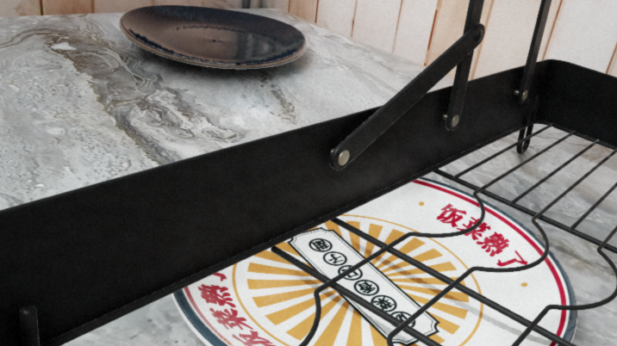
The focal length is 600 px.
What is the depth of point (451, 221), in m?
0.326
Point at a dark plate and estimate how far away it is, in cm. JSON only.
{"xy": [218, 48], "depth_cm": 55.0}
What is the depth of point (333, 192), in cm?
27.3
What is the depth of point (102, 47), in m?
0.524
